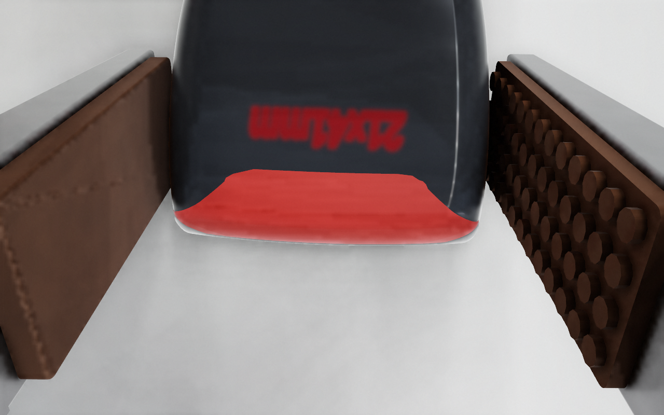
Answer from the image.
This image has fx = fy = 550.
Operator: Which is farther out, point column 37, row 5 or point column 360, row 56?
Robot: point column 37, row 5
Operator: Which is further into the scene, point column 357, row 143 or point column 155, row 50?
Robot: point column 155, row 50
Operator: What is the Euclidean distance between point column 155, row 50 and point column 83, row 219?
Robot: 6.4cm
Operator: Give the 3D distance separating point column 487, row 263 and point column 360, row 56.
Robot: 5.8cm
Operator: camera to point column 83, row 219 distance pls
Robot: 6.1cm
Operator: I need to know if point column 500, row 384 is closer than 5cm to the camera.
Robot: no
